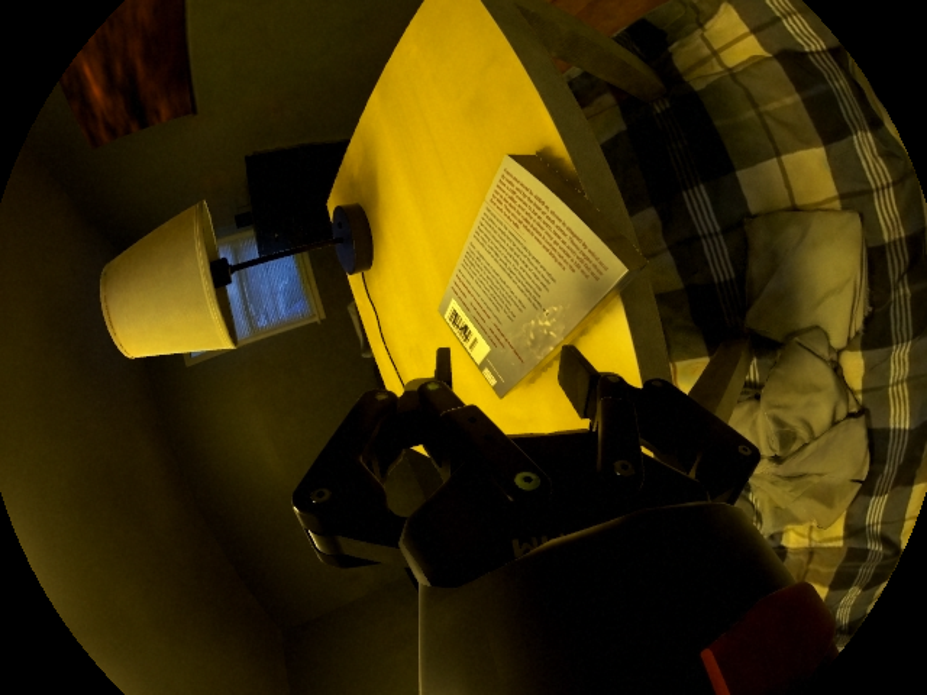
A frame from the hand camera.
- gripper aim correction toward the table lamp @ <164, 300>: Left 37 cm; up 1 cm
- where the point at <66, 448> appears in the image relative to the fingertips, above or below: Below
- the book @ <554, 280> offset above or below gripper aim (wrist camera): Up 3 cm
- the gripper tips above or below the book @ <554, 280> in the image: Below
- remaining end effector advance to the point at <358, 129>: 34 cm
